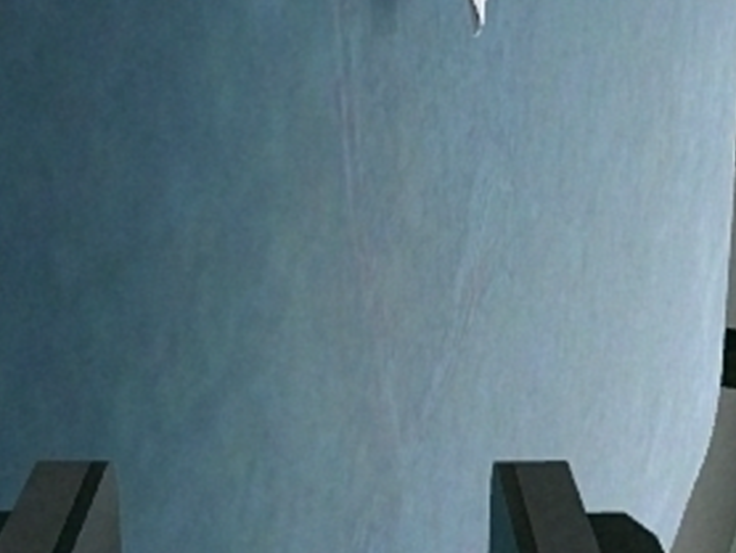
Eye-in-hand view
Q1. In three-dimensional space, how far apart are the point at (514, 482) and the point at (43, 525)?
A1. Somewhere around 4.1 cm.

Q2. What distance separates the point at (628, 551) from the camera?
A2. 14.0 cm or so.

Q3. Give the depth of the point at (56, 522) relative to the camera.
A3. I'd say 13.6 cm.

Q4. Let me know the depth of the point at (72, 485).
A4. Its depth is about 14.3 cm.

Q5. What is the depth value of the point at (520, 485)?
A5. 14.3 cm.

Q6. How far off is the point at (628, 551) from the point at (520, 485)?
A6. roughly 1.1 cm

Q7. What's the range from the camera to the point at (43, 525)?
A7. I'd say 13.5 cm.

Q8. In this picture, how far from the camera is the point at (62, 498)?
A8. Looks like 14.0 cm.

